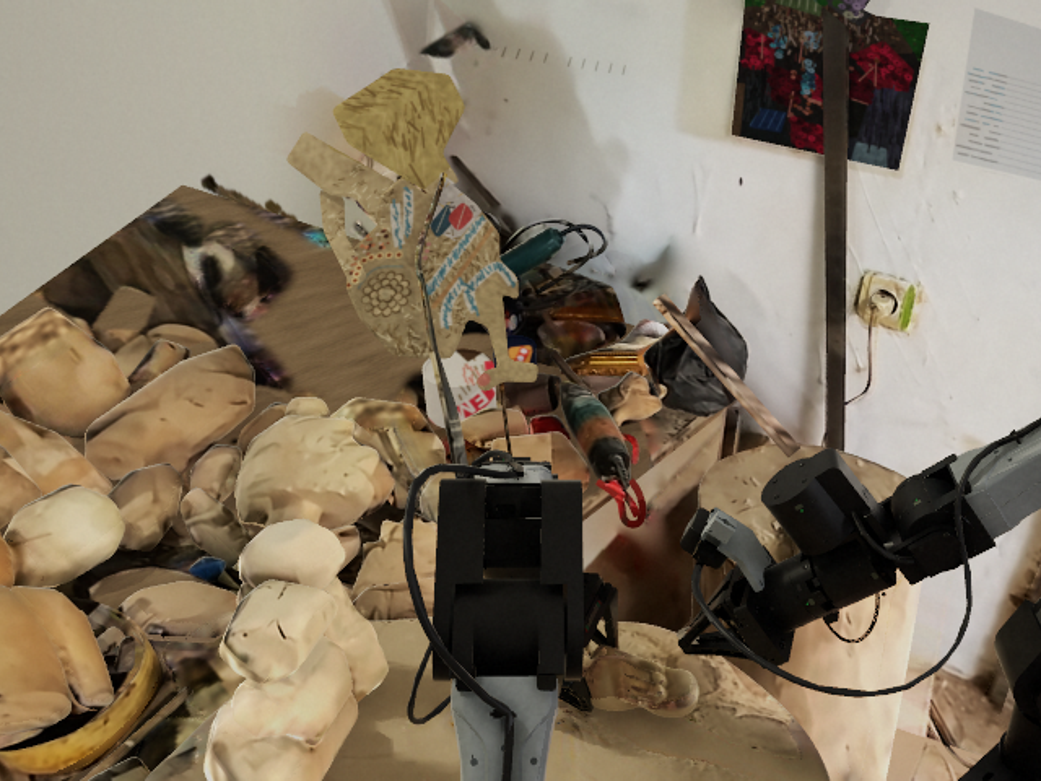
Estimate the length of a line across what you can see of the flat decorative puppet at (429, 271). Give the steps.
Physical span ≈ 16.0 cm
Edge pixels: (354, 306), (499, 240)
Span in the image = √((499 - 354)² + (306 - 240)²) = 159 px
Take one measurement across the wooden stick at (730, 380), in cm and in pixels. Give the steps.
Physical span ≈ 30.6 cm
Edge pixels: (657, 297), (795, 453)
Span in the image = √((795 - 657)² + (453 - 297)²) = 208 px
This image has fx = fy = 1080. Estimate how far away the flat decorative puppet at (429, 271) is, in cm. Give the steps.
Depth = focal length · physical span / span in the image = 1080 · 16.0 / 159 = 108.7 cm
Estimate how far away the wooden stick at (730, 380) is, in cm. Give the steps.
Depth = focal length · physical span / span in the image = 1080 · 30.6 / 208 = 158.9 cm
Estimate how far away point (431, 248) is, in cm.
109.0
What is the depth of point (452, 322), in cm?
110.2
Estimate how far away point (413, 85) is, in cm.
112.7
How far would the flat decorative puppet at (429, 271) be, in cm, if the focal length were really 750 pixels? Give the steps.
Depth = focal length · physical span / span in the image = 750 · 16.0 / 159 = 75.5 cm
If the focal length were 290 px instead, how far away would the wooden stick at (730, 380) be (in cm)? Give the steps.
Depth = focal length · physical span / span in the image = 290 · 30.6 / 208 = 42.7 cm
